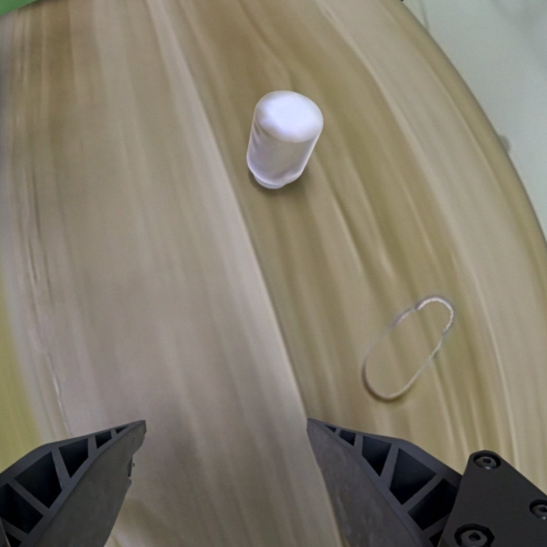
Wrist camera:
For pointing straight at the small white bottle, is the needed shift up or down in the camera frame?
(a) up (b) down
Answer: a
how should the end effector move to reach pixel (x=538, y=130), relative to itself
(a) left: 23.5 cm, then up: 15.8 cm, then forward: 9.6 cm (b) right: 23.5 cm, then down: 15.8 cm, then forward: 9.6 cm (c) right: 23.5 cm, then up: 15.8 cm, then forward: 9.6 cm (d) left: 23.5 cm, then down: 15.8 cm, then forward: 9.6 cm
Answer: c
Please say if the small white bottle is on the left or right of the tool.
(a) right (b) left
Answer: a
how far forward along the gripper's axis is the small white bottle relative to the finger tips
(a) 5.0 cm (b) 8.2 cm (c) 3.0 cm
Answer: a
